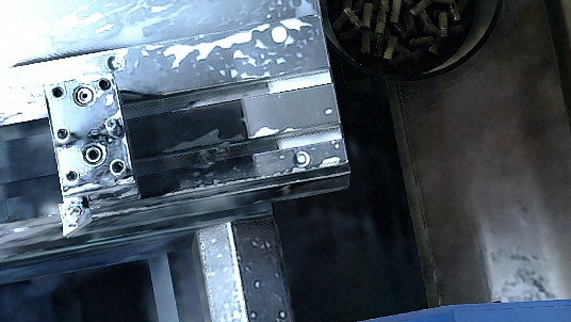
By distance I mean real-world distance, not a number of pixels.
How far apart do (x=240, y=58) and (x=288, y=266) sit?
53.9 centimetres

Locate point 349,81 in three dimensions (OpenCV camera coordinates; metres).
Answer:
(0.064, -0.079, 2.539)

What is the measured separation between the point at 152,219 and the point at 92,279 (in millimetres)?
258

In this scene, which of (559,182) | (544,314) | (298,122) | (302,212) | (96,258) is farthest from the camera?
(302,212)

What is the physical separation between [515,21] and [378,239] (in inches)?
11.48

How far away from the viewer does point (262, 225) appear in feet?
7.529

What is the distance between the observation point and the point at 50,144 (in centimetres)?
216.7

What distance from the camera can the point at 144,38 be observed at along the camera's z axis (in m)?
2.216

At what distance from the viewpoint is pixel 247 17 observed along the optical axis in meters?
2.219

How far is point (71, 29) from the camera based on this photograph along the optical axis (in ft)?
7.275

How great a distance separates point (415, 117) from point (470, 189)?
89 mm

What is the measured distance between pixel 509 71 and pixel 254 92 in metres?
0.427

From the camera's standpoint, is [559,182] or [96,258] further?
[559,182]

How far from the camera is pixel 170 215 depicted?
2238 millimetres

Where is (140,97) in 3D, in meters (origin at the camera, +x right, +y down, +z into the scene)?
(-0.124, -0.054, 2.175)

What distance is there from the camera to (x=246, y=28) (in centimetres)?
218.8

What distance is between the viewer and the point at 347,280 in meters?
2.678

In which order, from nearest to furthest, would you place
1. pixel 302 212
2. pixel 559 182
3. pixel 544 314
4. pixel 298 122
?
pixel 544 314
pixel 298 122
pixel 559 182
pixel 302 212

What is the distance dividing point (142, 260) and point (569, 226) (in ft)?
1.378

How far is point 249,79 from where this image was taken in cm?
217.8

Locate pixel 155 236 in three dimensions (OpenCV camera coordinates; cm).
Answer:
(-11.7, 6.7, 228.3)

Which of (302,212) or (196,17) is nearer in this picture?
(196,17)
